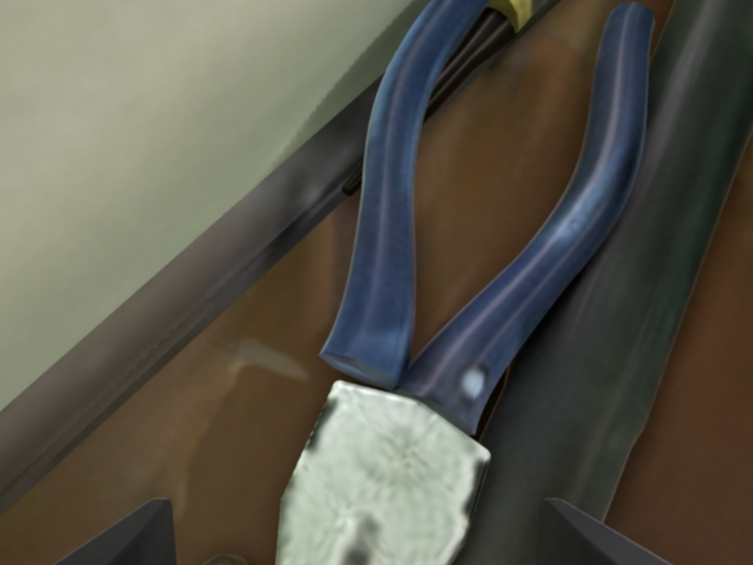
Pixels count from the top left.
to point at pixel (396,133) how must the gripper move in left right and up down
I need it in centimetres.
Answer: 1.2 cm right, 4.6 cm up
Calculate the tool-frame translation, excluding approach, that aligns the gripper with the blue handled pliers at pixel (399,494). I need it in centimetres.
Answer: 0.9 cm right, 1.6 cm down
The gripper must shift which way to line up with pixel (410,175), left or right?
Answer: Right
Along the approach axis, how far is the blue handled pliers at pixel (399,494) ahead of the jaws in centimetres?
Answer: ~3.1 cm
